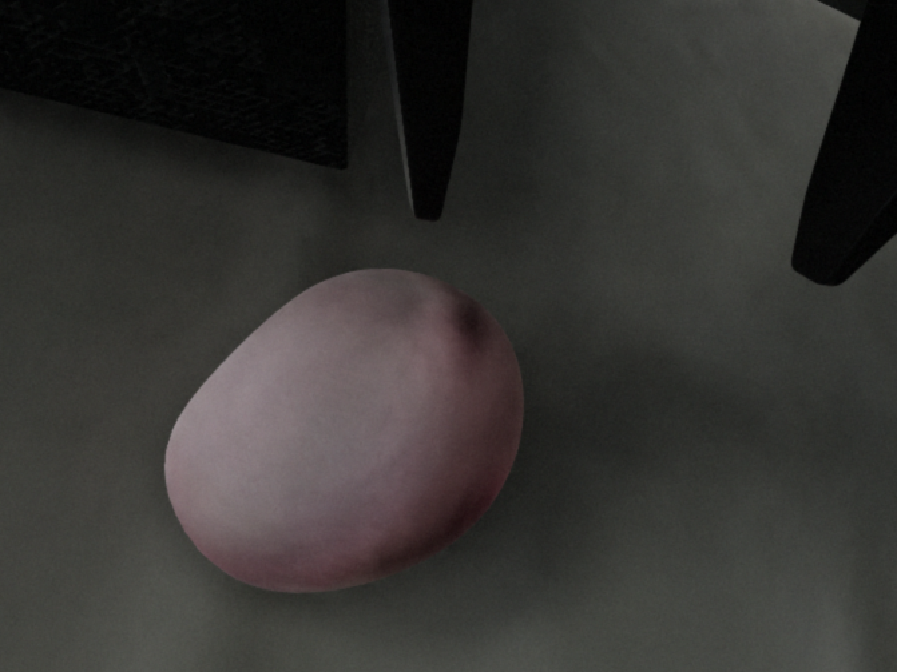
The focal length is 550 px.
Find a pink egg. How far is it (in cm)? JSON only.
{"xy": [391, 456], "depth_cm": 8.1}
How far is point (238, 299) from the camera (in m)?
0.139
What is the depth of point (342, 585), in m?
0.090
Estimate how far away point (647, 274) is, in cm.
19.6
